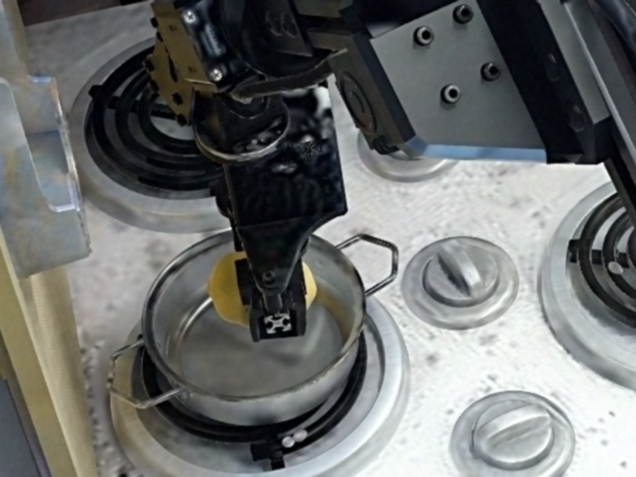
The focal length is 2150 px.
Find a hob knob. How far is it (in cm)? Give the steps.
Position in the image: (466, 271)
Edges: (427, 266), (497, 286)
Span in pixels = sqrt((497 - 427)^2 + (286 - 266)^2) = 73 px
True span: about 3.5 cm
Depth = focal length * true span / span in pixels = 2150 * 3.5 / 73 = 103.1 cm
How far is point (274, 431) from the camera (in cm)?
93.8
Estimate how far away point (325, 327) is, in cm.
97.0
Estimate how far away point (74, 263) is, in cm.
103.3
